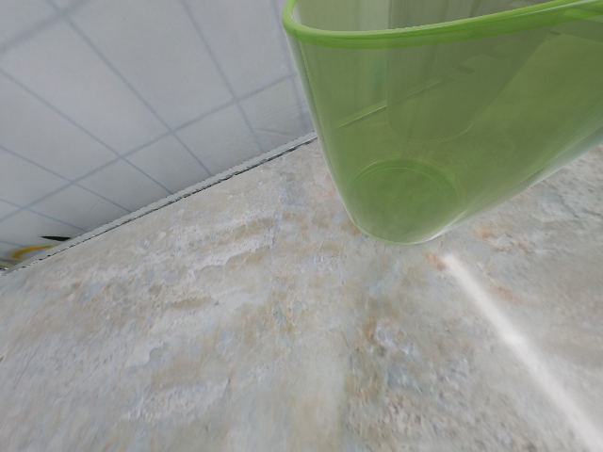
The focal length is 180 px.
How much distance separates the camera from point (16, 273) (centimeters)? No need to be exact.

The depth is 19 centimeters.

Pick the nearer of point (176, 102) and point (557, 330).

Should be point (557, 330).

How far away does point (244, 289) sit from the point where this was shot (centimeters)? No need to be exact.

The depth is 11 centimeters.

Depth estimate for point (195, 150), please. (Unit: centimeters) No need to be exact.

Approximately 22 centimeters.

Distance from point (176, 102) to point (244, 289) (centimeters)? No need to be exact.

Somewhere around 20 centimeters.

Tell me how far into the scene point (29, 110) sits, measured from the camera. (Unit: centimeters) No need to be exact.

It's 15 centimeters away.

Find the depth of point (79, 347). (Unit: centimeters) No need to be exact.

Its depth is about 12 centimeters.

